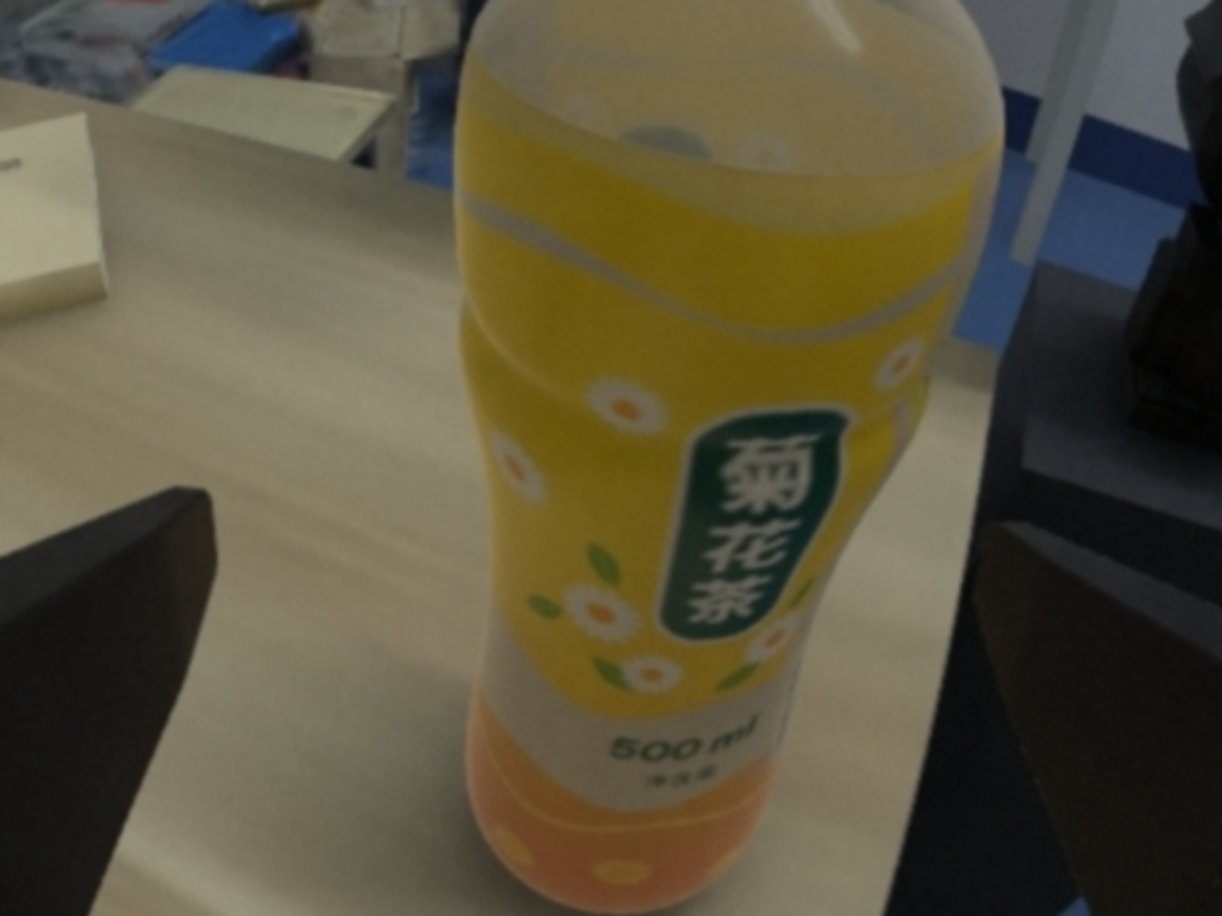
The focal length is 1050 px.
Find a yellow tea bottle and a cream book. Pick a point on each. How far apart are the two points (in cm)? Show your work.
Yellow tea bottle: at (737, 178), depth ≈ 9.1 cm
Cream book: at (33, 237), depth ≈ 35.6 cm
Difference in the image plane ≈ 21.9 cm
Depth difference = 35.6 - 9.1 = 26.5 cm
Straight-line distance = √(difference in the image plane² + depth difference²) = √(21.9² + 26.5²) = 34.4 cm
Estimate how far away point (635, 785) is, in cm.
16.1
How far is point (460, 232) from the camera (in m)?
0.119
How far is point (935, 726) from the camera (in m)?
0.409
